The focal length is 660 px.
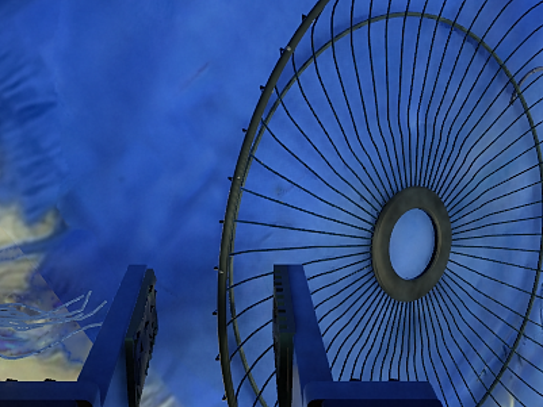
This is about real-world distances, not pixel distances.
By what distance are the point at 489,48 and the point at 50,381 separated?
284 millimetres

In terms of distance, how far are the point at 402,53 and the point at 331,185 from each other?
0.227 feet

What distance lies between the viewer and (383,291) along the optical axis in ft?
1.037

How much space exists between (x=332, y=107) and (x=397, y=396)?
6.57 inches

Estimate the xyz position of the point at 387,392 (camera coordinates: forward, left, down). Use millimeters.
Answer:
(134, -23, 38)

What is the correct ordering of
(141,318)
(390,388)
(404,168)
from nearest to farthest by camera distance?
(390,388) → (141,318) → (404,168)

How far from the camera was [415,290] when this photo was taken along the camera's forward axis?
0.327 meters

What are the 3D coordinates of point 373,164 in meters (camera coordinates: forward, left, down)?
(0.304, -0.046, -0.018)

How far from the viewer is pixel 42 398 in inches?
5.08

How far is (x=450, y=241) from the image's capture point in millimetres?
340

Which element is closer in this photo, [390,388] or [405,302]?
[390,388]

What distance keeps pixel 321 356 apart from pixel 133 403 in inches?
2.02

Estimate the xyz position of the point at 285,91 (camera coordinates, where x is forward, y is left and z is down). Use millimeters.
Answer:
(265, -5, -45)

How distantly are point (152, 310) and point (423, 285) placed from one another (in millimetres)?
175

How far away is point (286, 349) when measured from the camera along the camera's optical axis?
0.553 ft

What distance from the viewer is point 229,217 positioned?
0.676ft

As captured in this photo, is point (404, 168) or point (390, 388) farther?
point (404, 168)

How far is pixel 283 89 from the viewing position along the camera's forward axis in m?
0.266

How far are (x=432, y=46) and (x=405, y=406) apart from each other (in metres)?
0.219

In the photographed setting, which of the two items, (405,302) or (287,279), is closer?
(287,279)

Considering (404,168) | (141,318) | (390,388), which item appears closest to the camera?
(390,388)

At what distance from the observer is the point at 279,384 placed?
17.2 centimetres

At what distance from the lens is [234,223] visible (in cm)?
25.7
